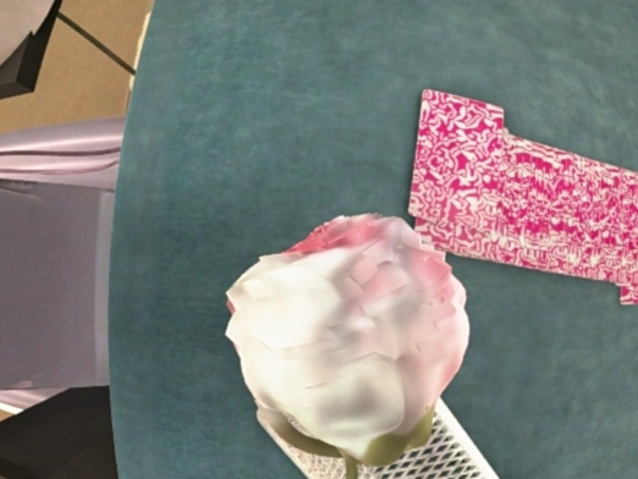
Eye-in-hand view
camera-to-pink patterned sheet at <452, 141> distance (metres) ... 0.24
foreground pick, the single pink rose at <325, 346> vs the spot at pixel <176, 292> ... single pink rose at <325, 346>
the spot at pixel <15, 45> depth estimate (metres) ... 0.24
